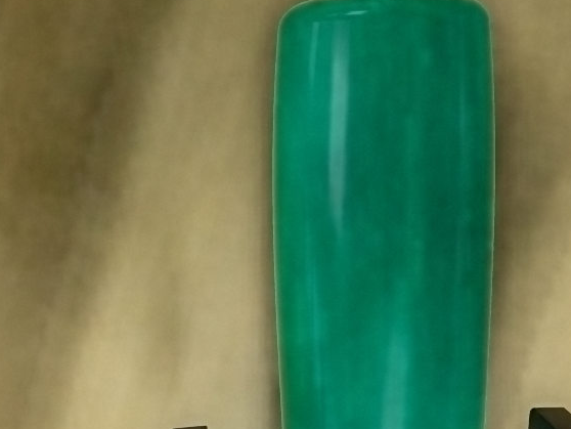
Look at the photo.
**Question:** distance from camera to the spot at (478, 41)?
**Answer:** about 0.155 m

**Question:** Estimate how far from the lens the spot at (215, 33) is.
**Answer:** about 0.176 m

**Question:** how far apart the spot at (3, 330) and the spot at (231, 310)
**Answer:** about 0.053 m

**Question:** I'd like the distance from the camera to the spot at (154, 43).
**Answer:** about 0.175 m

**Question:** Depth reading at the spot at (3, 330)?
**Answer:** about 0.182 m

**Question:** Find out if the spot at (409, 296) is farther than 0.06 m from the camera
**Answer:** yes

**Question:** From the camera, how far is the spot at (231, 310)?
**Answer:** about 0.186 m

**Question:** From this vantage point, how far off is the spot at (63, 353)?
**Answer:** about 0.184 m

